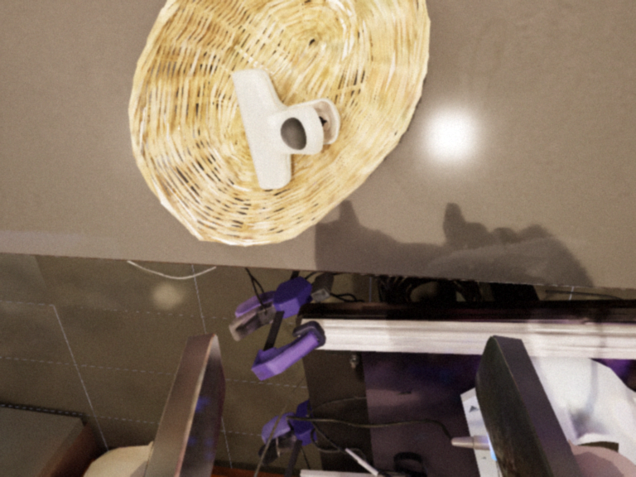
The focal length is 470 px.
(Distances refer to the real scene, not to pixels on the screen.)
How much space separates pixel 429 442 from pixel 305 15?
0.520 metres

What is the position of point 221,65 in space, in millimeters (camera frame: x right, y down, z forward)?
(-70, -126, 340)

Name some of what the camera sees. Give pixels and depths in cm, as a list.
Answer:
- wicker basket (401, 25): 27.6 cm

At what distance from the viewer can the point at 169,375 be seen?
1.869 meters

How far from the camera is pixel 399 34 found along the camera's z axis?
0.912ft

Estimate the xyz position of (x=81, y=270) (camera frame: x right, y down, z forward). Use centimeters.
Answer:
(-85.2, 11.5, 168.0)

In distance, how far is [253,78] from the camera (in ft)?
1.048

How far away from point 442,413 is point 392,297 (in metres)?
0.152

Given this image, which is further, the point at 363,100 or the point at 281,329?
the point at 281,329

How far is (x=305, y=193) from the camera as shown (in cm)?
35.1

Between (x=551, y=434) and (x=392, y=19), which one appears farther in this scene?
(x=392, y=19)

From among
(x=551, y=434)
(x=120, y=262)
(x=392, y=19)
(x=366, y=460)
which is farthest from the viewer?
(x=120, y=262)

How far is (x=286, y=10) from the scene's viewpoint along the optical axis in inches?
12.41

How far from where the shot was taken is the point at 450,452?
1.956ft

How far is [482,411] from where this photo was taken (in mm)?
115

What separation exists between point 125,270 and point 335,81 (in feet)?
4.928

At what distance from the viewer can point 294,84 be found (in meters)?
0.336
